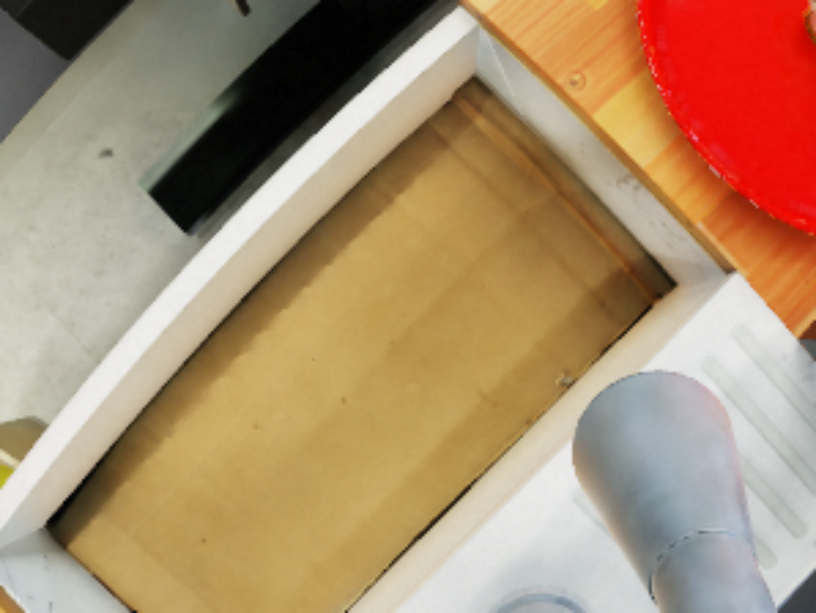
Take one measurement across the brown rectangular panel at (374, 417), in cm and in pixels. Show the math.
True span ~ 14.9 cm
Edge pixels: (249, 291), (457, 500)
Apparent span = sqrt((457 - 249)**2 + (500 - 291)**2) = 295 px
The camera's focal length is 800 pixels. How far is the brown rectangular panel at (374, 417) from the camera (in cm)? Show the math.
Distance = focal length * true span / apparent span = 800 * 14.9 / 295 = 40.4 cm
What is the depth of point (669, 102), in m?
0.280
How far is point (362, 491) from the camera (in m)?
0.399
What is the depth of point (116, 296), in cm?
81.9
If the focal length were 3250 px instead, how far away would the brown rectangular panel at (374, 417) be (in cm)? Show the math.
Distance = focal length * true span / apparent span = 3250 * 14.9 / 295 = 164.2 cm
